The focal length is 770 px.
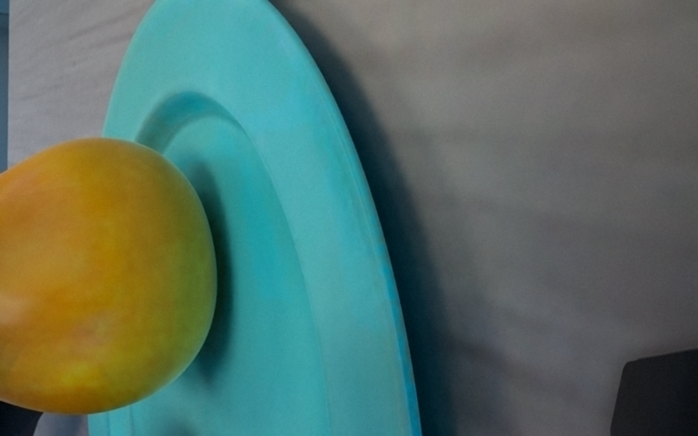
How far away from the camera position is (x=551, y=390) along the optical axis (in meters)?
0.11

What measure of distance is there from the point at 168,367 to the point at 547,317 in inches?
4.37

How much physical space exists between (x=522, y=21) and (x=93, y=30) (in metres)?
0.30

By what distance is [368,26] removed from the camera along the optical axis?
15.7 centimetres

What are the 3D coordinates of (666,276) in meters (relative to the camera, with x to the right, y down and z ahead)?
(0.040, 0.007, 0.097)

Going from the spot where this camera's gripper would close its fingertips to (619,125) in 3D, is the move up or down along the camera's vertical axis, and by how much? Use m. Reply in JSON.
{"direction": "up", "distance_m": 0.034}

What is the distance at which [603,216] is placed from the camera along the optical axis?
0.10m

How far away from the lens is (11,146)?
0.64 metres

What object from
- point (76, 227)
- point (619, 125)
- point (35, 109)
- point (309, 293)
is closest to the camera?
point (619, 125)

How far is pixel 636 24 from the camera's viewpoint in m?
0.10

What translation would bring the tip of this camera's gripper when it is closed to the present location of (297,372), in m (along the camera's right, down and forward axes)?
(-0.006, 0.014, 0.082)

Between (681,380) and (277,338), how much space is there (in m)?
0.12

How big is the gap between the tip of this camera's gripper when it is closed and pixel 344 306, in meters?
0.05

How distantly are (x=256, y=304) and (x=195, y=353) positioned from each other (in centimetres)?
2.4

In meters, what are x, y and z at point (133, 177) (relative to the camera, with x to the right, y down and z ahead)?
(-0.054, -0.010, 0.193)

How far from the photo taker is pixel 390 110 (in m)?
0.15

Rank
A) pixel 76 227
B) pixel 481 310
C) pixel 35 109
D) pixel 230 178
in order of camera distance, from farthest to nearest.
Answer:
pixel 35 109, pixel 230 178, pixel 76 227, pixel 481 310

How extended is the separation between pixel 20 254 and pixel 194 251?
0.134 ft

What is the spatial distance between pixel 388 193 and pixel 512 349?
43mm

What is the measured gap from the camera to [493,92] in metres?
0.12

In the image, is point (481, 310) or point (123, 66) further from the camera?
point (123, 66)

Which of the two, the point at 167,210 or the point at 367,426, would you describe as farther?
the point at 167,210

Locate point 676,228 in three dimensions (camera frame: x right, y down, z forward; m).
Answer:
(0.041, 0.001, 0.095)

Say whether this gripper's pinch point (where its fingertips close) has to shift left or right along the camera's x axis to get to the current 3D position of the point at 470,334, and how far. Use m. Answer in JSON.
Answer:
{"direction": "right", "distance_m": 0.026}

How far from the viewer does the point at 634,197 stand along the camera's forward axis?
0.330ft

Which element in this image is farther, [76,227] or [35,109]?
[35,109]

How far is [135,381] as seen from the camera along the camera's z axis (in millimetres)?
188
